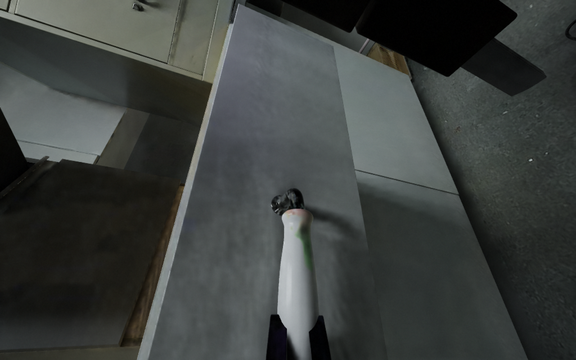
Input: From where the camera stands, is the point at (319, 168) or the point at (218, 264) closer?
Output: the point at (218, 264)
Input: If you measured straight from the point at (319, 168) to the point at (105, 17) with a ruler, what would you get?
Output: about 27.4 inches
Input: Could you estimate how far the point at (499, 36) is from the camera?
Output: about 29.8 inches
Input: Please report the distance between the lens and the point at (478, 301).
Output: about 20.0 inches
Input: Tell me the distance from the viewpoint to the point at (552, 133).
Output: about 23.2 inches
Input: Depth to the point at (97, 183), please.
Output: about 19.9 inches
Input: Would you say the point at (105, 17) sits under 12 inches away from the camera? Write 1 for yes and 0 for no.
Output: 0
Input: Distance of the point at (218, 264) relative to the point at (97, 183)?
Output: about 22.4 inches
